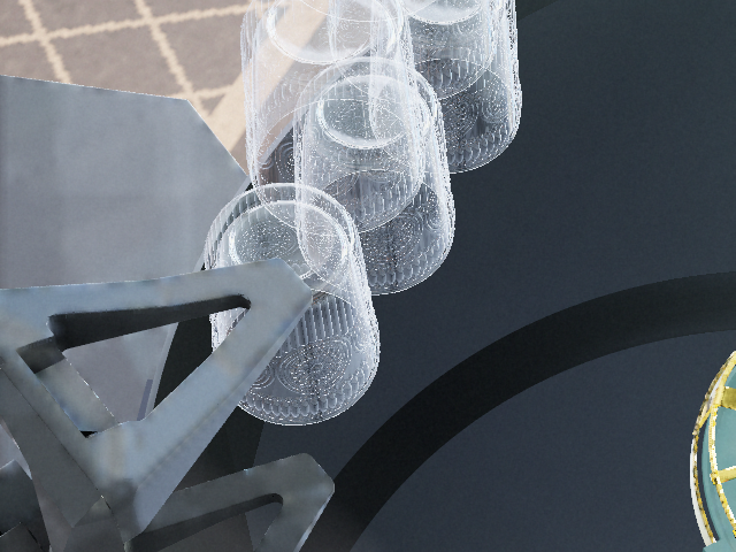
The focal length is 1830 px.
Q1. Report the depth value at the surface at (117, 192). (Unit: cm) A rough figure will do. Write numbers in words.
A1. one hundred eighteen centimetres

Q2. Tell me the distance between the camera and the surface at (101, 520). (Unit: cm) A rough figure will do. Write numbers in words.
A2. forty centimetres

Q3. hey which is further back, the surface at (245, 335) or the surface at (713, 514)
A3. the surface at (713, 514)

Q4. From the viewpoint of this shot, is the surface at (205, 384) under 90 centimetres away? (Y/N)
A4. Y

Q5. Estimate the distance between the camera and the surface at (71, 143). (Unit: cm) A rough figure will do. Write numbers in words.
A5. one hundred twenty centimetres

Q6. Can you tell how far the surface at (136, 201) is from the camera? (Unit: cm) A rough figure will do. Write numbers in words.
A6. one hundred seventeen centimetres

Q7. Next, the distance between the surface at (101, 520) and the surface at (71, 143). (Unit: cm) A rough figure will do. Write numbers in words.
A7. eighty-three centimetres

